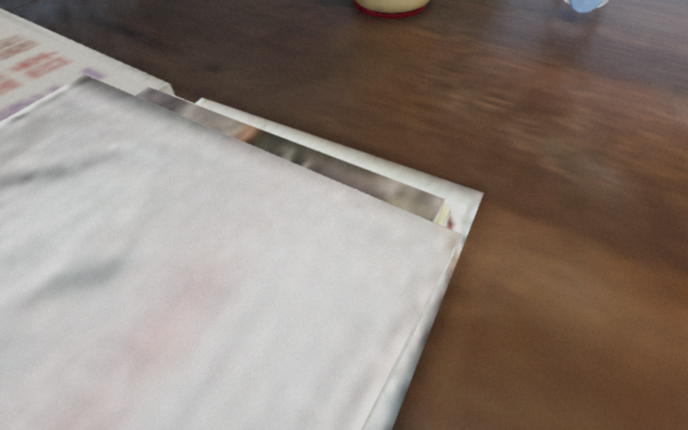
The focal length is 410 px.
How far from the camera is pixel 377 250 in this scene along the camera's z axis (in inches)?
6.50

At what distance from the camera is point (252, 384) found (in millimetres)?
132

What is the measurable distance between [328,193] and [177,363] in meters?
0.091

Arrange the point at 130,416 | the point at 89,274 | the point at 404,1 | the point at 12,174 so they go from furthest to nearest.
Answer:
1. the point at 404,1
2. the point at 12,174
3. the point at 89,274
4. the point at 130,416

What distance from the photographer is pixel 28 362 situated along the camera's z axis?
5.39 inches

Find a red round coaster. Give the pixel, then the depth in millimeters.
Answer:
[407, 14], 457 millimeters

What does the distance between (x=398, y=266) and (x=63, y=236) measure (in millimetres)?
140

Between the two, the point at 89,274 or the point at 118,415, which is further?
the point at 89,274

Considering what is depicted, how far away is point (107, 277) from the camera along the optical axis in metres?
0.158

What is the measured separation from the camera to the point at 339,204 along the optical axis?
18.1 cm

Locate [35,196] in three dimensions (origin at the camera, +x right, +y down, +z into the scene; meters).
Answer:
(-0.140, -0.008, 0.184)

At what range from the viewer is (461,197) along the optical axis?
0.267 meters

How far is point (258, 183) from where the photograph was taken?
18.9 centimetres

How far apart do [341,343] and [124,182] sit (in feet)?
0.421

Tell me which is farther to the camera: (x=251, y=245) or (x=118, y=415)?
(x=251, y=245)

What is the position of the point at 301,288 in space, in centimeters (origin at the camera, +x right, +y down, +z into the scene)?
(-1.6, 2.8, 15.4)

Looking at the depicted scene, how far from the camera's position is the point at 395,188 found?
20.9 cm

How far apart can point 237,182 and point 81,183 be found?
0.239 ft
